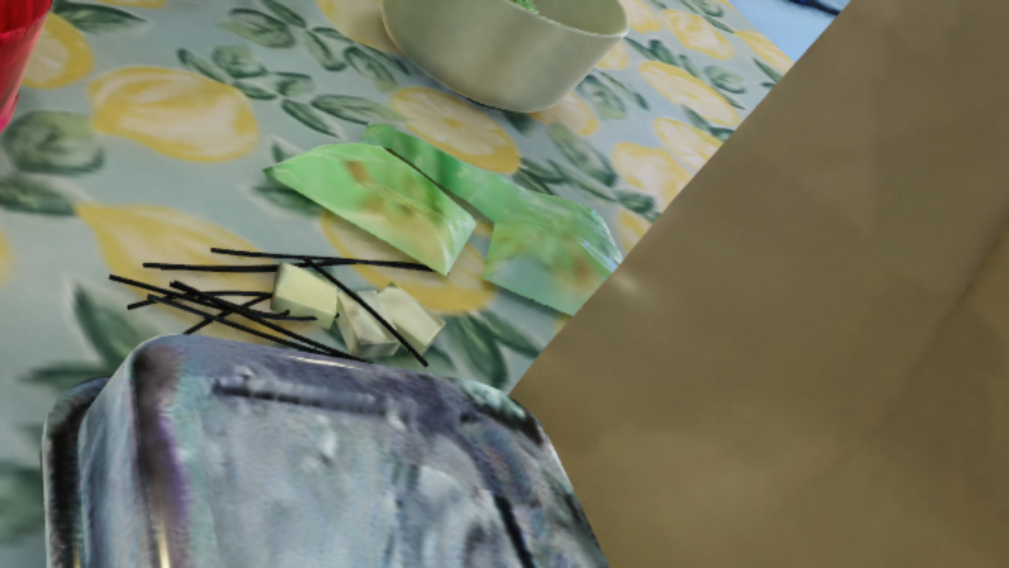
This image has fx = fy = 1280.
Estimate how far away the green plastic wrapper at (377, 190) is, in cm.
55.3
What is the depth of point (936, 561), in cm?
38.9
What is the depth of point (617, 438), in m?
0.427
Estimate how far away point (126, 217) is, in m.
0.477
